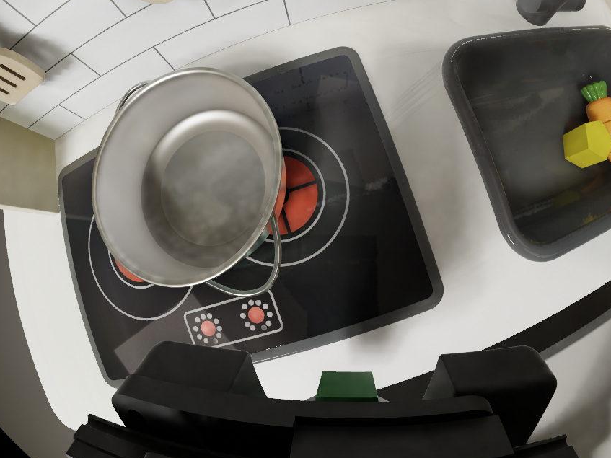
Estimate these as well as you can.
L/R of the silver pot @ x=192, y=195 w.r.t. gripper	left
the wooden slotted spatula @ x=11, y=84 ahead of fingertips along the tool axis	1.8 cm
end effector lateral offset to the wooden slotted spatula @ x=11, y=84	20.5 cm to the left
the silver pot @ x=192, y=195 approach-axis distance ahead of gripper	8.6 cm
tip-to-yellow block @ x=583, y=140 offset	21.6 cm to the right, then 12.6 cm up, then 14.1 cm forward
